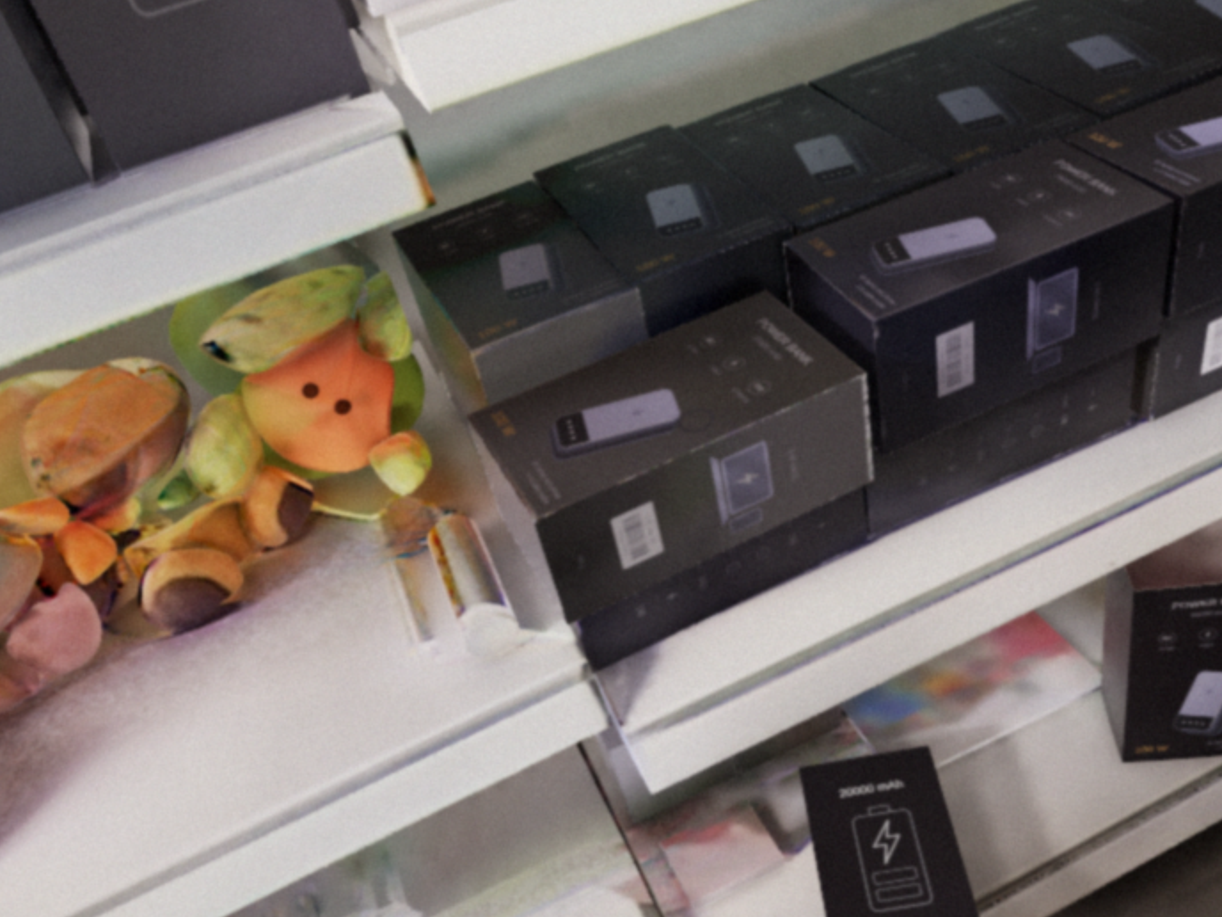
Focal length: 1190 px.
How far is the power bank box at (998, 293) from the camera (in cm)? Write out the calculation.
True span ≈ 12.9 cm
Edges: (948, 179), (1040, 386)
Span in the image = sqrt((1040 - 948)^2 + (386 - 179)^2) = 227 px
Distance from the camera = focal length * true span / span in the image = 1190 * 12.9 / 227 = 67.6 cm
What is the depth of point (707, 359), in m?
0.612
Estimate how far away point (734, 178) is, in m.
0.727
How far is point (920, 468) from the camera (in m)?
0.679
